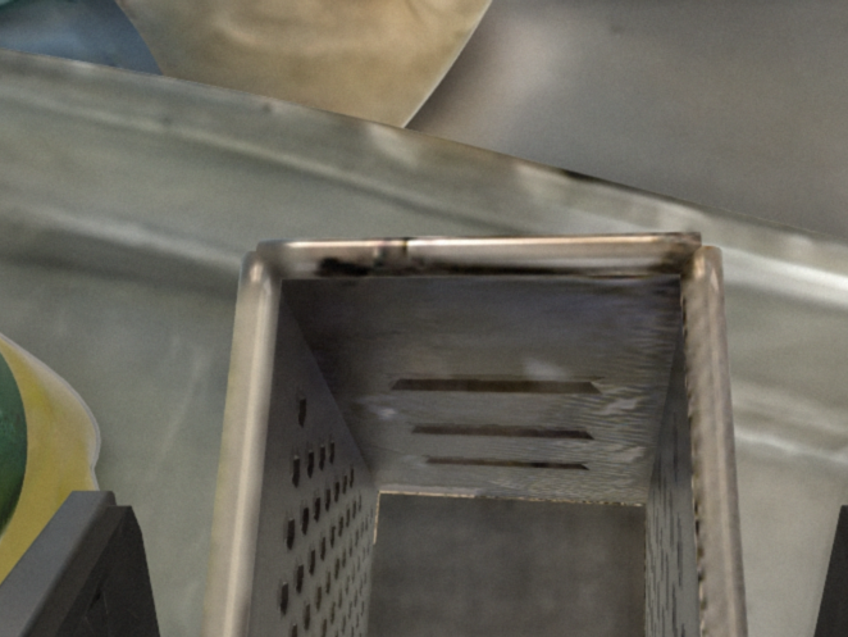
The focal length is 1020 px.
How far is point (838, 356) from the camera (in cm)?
20.2
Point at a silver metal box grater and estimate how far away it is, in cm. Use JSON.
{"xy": [377, 385], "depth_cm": 12.7}
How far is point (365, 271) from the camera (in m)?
0.083
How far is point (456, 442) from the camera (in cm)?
16.5
